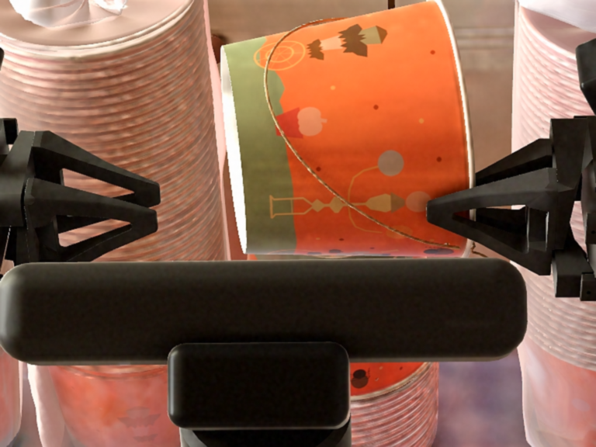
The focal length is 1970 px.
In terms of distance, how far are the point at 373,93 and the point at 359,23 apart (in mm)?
60

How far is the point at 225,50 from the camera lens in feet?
3.901

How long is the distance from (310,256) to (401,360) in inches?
32.78

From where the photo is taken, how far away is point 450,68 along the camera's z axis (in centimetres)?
115.2

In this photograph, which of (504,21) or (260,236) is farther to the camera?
(504,21)

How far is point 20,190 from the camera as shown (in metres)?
1.134

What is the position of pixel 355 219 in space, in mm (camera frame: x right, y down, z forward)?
(34, -3, 1169)

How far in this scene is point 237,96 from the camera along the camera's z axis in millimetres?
1157

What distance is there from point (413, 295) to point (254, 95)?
0.518 metres

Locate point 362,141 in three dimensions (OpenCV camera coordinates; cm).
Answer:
(3.7, -4.8, 114.8)

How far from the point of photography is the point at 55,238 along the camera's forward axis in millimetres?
1158

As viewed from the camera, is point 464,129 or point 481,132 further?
point 481,132

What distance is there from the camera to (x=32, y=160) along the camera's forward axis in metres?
1.169

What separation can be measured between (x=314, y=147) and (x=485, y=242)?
116mm

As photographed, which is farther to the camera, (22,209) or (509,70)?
(509,70)

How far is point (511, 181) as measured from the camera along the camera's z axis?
1.139 m

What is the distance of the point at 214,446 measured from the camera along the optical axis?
668 mm
